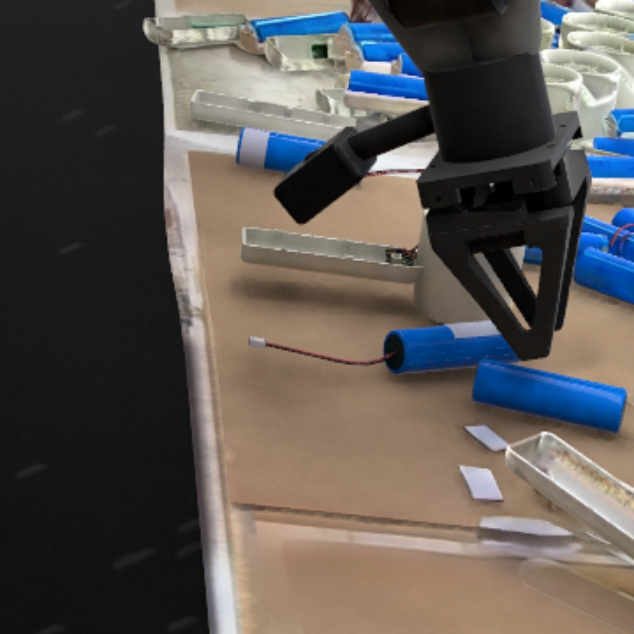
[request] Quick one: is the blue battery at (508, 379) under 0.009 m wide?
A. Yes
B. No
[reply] B
